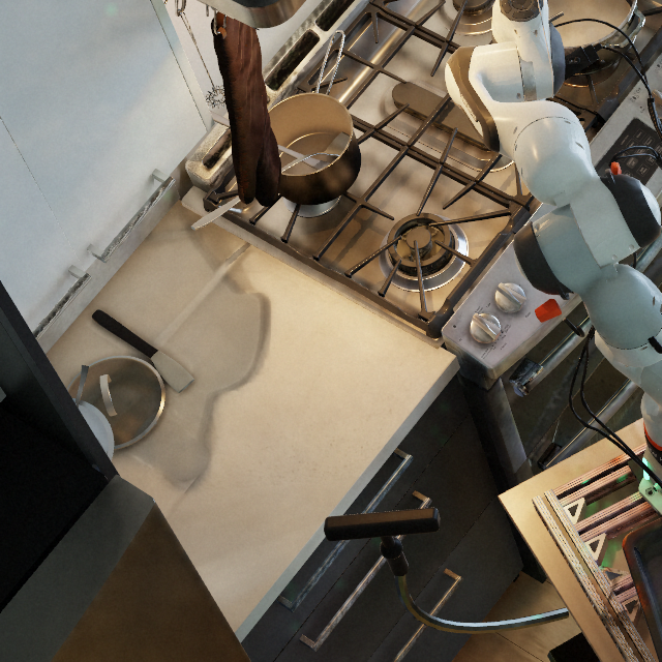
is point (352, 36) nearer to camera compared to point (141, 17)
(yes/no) no
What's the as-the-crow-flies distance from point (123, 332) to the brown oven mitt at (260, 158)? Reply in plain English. Taking depth into account, point (123, 332) and the brown oven mitt at (260, 158) are 0.53 meters apart.
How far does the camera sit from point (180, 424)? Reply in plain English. Relative to the camera, point (180, 424) sits at a depth of 4.34 meters.
